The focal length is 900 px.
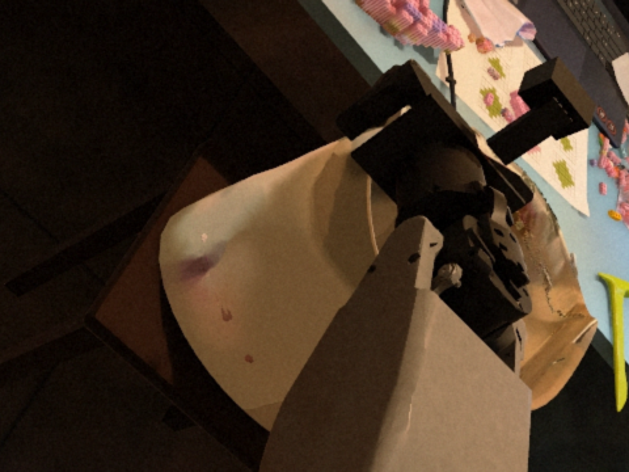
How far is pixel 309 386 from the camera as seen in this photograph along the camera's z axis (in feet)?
1.44

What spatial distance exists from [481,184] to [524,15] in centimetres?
66.8

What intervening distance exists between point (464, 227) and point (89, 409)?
1.04m

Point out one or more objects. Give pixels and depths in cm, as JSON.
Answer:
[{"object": "yellow green hammer", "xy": [616, 294], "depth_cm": 106.0}, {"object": "crumpled pink paper", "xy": [499, 32], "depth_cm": 104.4}, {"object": "large pink block model", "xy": [397, 13], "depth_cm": 88.6}]

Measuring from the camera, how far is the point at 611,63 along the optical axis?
4.141 ft

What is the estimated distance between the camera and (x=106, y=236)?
1.16 metres

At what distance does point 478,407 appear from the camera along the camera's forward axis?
0.42 metres

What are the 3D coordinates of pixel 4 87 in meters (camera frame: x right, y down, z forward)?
(-0.504, -0.242, 1.445)

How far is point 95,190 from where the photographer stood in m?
1.51

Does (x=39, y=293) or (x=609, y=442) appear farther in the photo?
(x=609, y=442)

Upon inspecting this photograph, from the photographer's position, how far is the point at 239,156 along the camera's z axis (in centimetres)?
178.0

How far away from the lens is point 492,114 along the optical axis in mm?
1004

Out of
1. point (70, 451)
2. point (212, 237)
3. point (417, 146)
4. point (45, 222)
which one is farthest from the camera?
point (45, 222)

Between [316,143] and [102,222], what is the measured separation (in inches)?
33.70

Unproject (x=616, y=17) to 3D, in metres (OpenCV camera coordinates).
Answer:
(0.436, -0.315, 1.321)

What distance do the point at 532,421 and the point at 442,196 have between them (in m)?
1.25

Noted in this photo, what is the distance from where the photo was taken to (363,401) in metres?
0.40

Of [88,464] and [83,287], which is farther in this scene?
[83,287]
